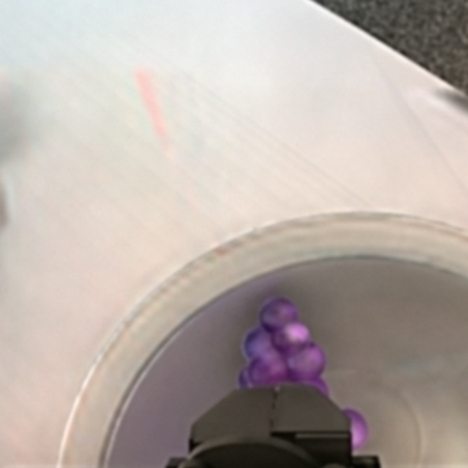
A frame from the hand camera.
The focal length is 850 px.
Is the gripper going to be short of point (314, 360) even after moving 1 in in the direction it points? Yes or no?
Yes.
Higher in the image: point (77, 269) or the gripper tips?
Point (77, 269) is higher in the image.
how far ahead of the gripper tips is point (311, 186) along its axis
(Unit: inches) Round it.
1 in forward.
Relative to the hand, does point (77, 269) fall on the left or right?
Should be left.
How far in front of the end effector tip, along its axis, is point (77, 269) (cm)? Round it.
Still 3 cm.
